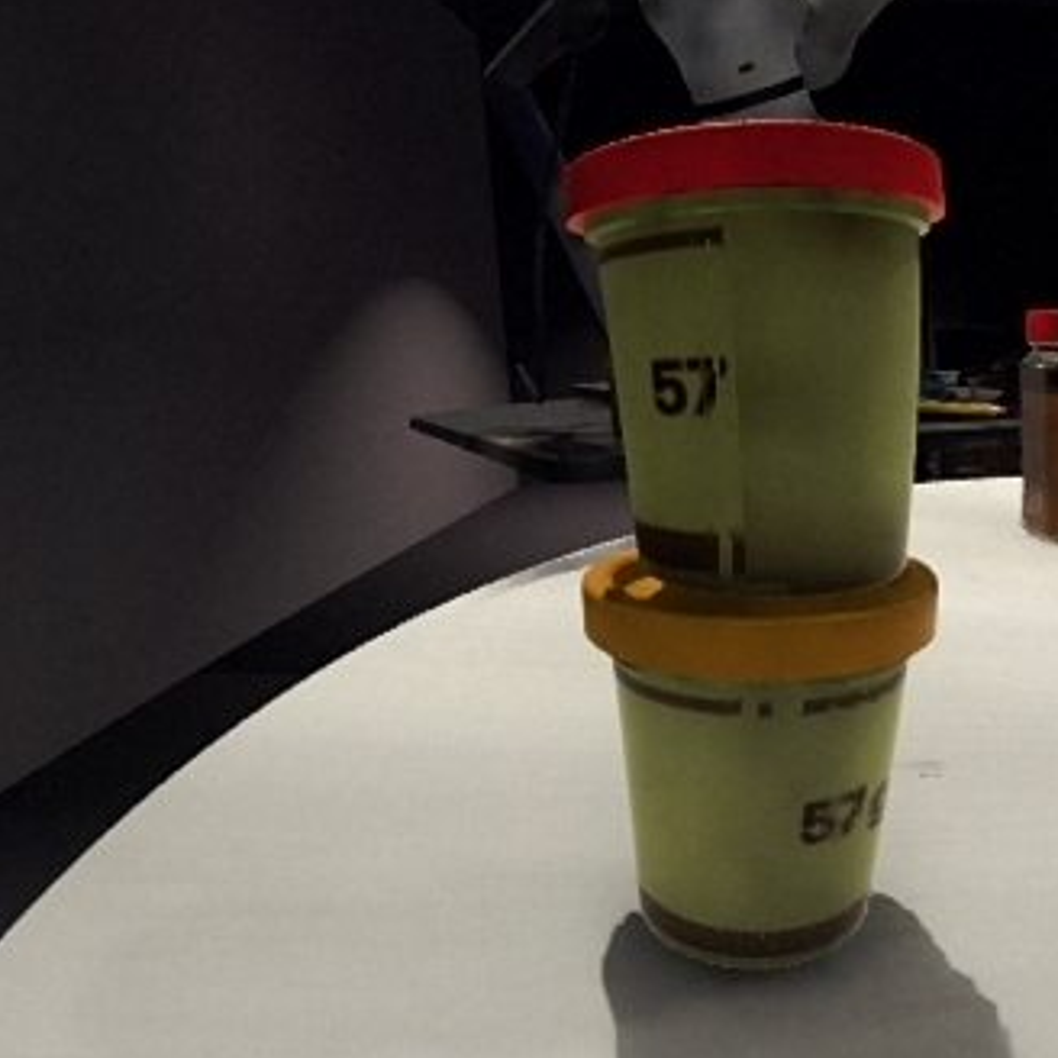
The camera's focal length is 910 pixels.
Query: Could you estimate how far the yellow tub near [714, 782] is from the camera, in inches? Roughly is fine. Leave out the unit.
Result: 4
